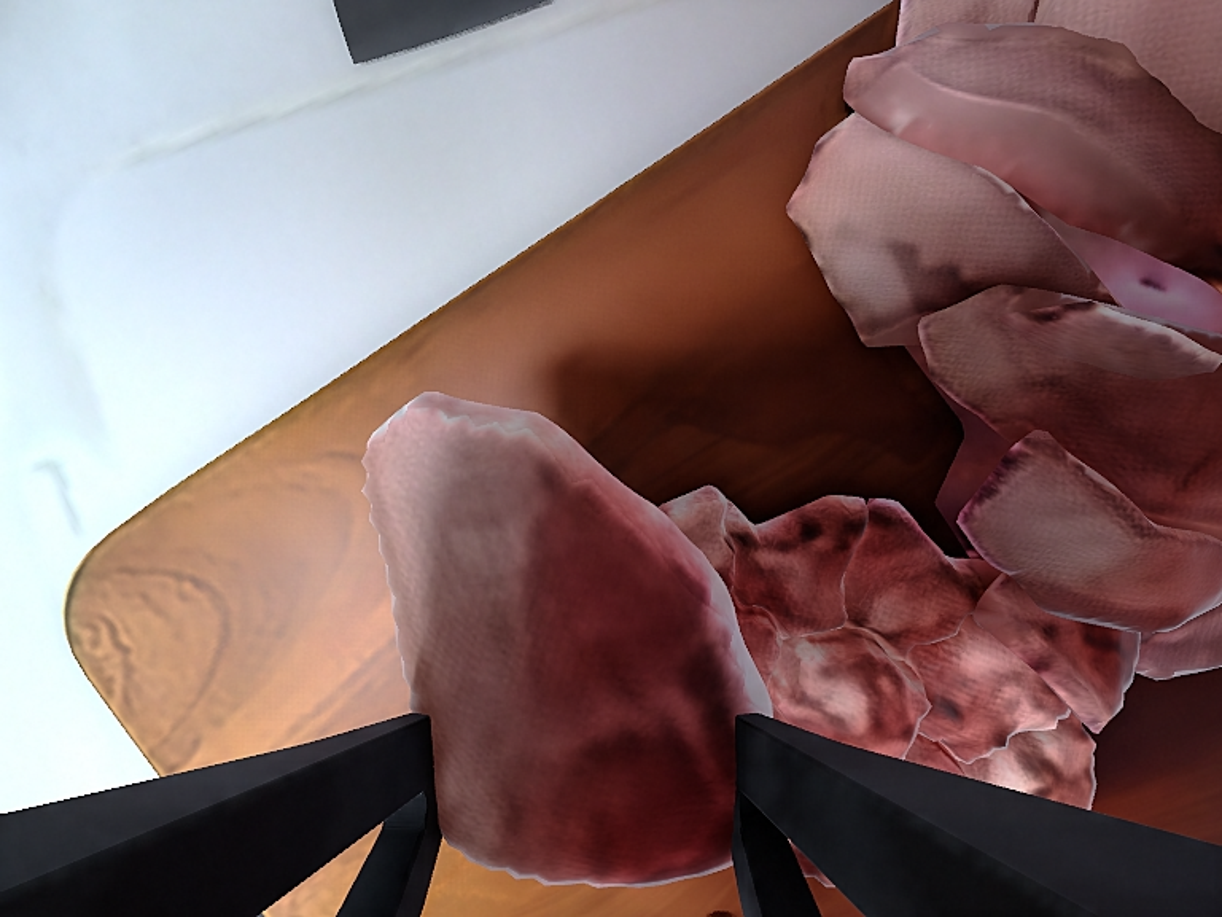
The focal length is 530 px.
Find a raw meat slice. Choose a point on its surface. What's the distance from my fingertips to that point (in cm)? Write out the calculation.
Where the fingertips would meet: pixel (587, 742), depth ≈ 8.9 cm
Raw meat slice: pixel (597, 602), depth ≈ 7.3 cm
Forward = object depth − fingertip depth = 7.3 − 8.9 = -1.6 cm
Right of the fingertips ≈ 0.2 cm
Down from the fingertips ≈ -2.8 cm
Distance = √(forward² + right² + down²) = √((-1.6)² + 0.2² + (-2.8)²) = 3.2 cm
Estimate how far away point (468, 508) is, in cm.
7.3
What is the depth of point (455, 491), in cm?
7.3
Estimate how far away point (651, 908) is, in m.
0.14
